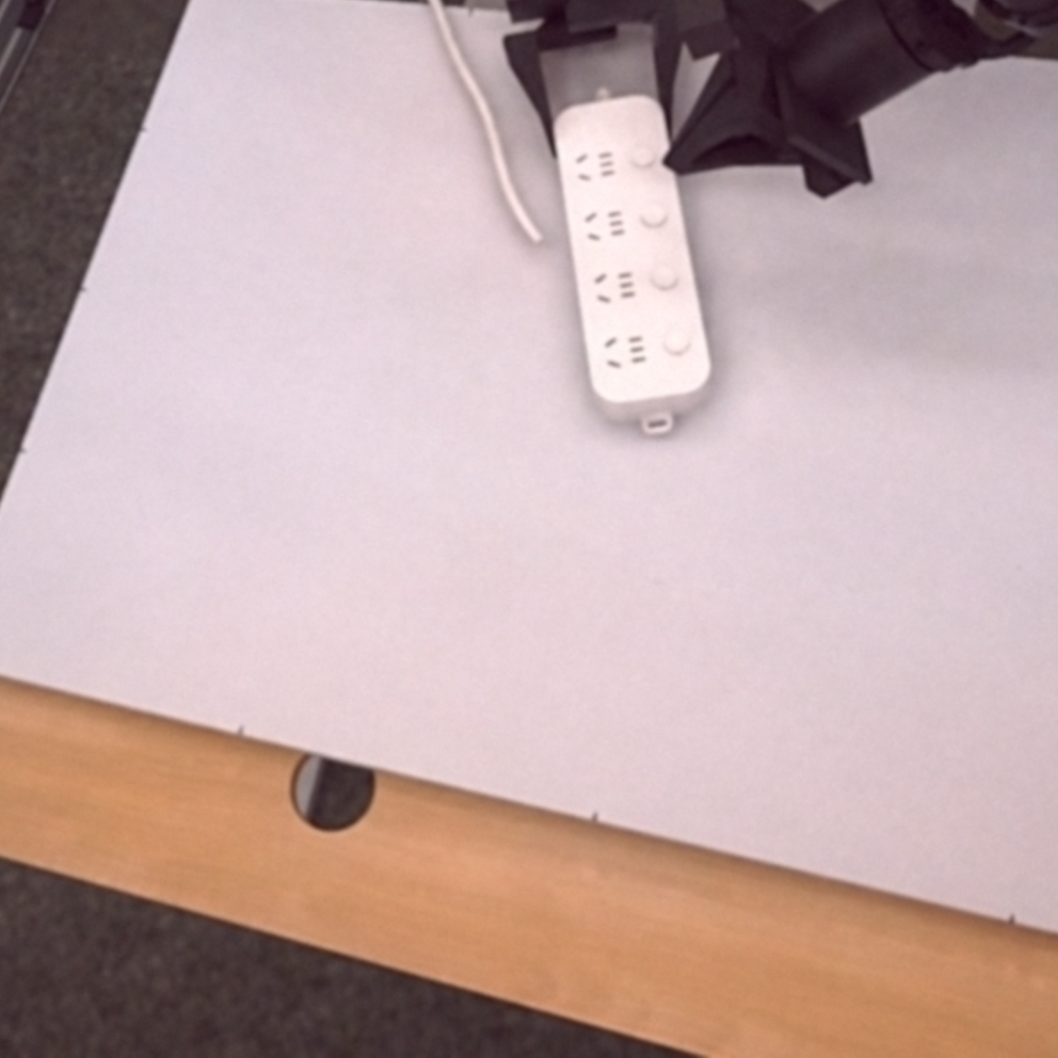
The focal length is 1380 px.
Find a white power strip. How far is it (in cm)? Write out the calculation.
Location: (648, 351)
Edge pixels: (574, 269), (687, 252)
Size in pixels = sqrt((687 - 574)^2 + (269 - 252)^2) = 114 px
Physical size: about 6.7 cm
Depth = focal length * physical size / size in pixels = 1380 * 6.7 / 114 = 81.1 cm
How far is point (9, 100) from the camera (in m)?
1.823
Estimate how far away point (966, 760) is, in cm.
69.9
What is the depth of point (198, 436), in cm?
85.0
